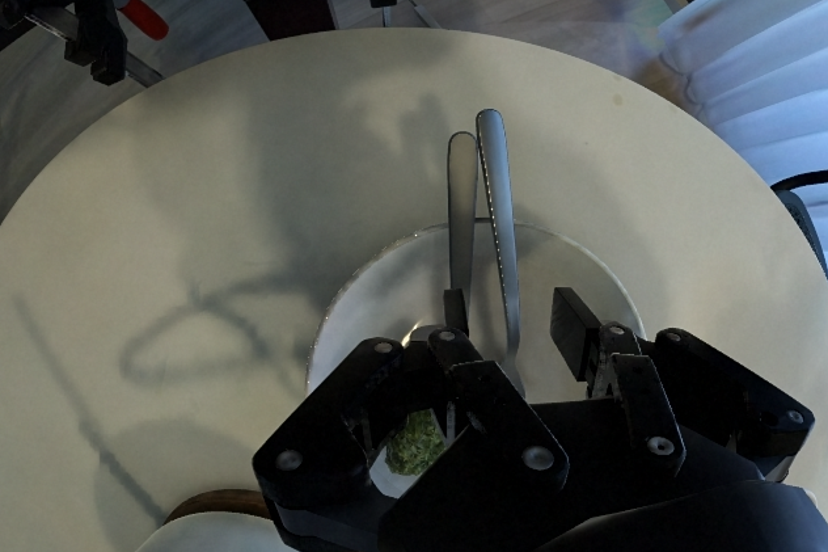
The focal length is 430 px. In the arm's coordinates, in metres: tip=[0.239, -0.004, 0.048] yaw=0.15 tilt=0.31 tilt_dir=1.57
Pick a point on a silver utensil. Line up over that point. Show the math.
Silver utensil: pixel (460, 232)
Going straight down, the gripper lands at: (477, 293)
Offset right in the image ≈ -0.015 m
Offset up in the image ≈ 0.033 m
Image right, in the arm's axes = (cos(yaw), sin(yaw)) = (cos(0.15), sin(0.15)) = (0.989, 0.149)
Image up, in the arm's axes = (-sin(yaw), cos(yaw)) = (-0.149, 0.989)
Move = offset right · image right + offset up · image up = -0.015 · (0.989, 0.149) + 0.033 · (-0.149, 0.989) = (-0.020, 0.030) m
Target = tip + move = (0.239, -0.004) + (-0.020, 0.030) = (0.219, 0.026) m
Length of the move = √((-0.020)² + 0.030²) = 0.036 m
Lined up before the move (within 0.02 m)? 0.036 ≥ 0.02, so no
